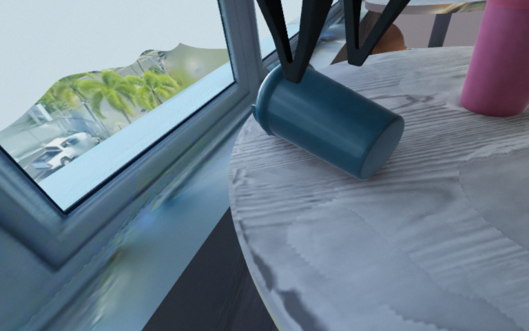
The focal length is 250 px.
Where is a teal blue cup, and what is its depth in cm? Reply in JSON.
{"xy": [335, 116], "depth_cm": 20.6}
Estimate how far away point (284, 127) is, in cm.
24.3
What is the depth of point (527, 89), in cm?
25.1
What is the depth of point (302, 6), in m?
0.148
